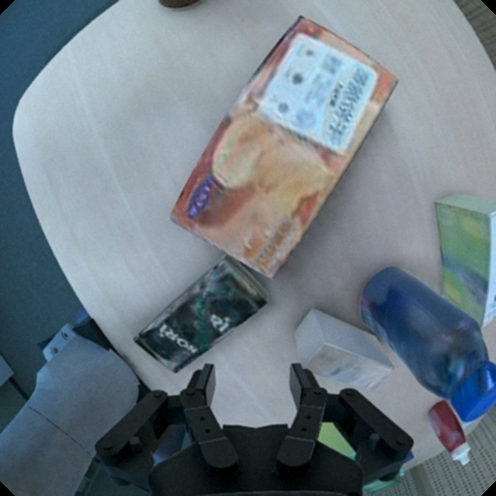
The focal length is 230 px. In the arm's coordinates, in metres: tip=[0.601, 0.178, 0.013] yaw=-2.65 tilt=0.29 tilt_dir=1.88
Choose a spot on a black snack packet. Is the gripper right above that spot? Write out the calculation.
Black snack packet: pixel (228, 282)
Going straight down, the gripper lands at: (256, 311)
Offset right in the image ≈ -0.026 m
Offset up in the image ≈ 0.045 m
Image right, in the arm's axes = (cos(yaw), sin(yaw)) = (cos(-2.65), sin(-2.65)) = (-0.882, -0.472)
Image up, in the arm's axes = (-sin(yaw), cos(yaw)) = (0.472, -0.882)
Move = offset right · image right + offset up · image up = -0.026 · (-0.882, -0.472) + 0.045 · (0.472, -0.882) = (0.044, -0.027) m
Target = tip + move = (0.601, 0.178) + (0.044, -0.027) = (0.645, 0.151) m
Length of the move = √(0.044² + (-0.027)²) = 0.052 m
Lined up (within 0.02 m)? 0.052 ≥ 0.02, so no
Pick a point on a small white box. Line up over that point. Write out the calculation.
Small white box: pixel (339, 355)
Going straight down, the gripper lands at: (256, 311)
Offset right in the image ≈ 0.076 m
Offset up in the image ≈ -0.009 m
Image right, in the arm's axes = (cos(yaw), sin(yaw)) = (cos(-2.65), sin(-2.65)) = (-0.882, -0.472)
Image up, in the arm's axes = (-sin(yaw), cos(yaw)) = (0.472, -0.882)
Move = offset right · image right + offset up · image up = 0.076 · (-0.882, -0.472) + (-0.009) · (0.472, -0.882) = (-0.071, -0.028) m
Target = tip + move = (0.601, 0.178) + (-0.071, -0.028) = (0.530, 0.150) m
Length of the move = √((-0.071)² + (-0.028)²) = 0.076 m
Lined up to begin with (within 0.02 m)? 0.076 ≥ 0.02, so no
